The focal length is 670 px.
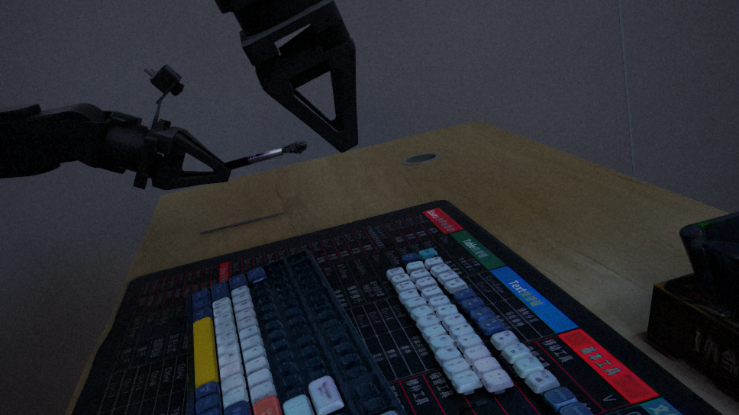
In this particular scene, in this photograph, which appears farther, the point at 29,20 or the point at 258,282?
the point at 29,20

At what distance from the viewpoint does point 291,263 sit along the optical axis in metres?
0.650

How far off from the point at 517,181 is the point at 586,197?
0.408ft

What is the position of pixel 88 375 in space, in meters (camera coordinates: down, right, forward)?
(0.145, -0.241, 0.570)

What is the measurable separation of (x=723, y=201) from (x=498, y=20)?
0.831 metres

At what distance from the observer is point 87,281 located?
1556 millimetres

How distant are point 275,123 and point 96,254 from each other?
517 millimetres

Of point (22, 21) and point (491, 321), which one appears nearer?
point (491, 321)

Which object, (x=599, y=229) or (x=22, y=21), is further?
(x=22, y=21)

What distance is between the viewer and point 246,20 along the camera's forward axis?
1.442ft

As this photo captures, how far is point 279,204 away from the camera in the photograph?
987 millimetres

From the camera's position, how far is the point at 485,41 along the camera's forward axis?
62.93 inches

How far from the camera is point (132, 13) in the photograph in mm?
1431

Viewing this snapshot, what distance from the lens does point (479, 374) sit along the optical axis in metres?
0.437

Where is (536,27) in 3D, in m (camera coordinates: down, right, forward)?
(-0.434, 0.402, 1.614)

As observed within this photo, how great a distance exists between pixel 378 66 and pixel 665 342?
1.214 meters

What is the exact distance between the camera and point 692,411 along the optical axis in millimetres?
376

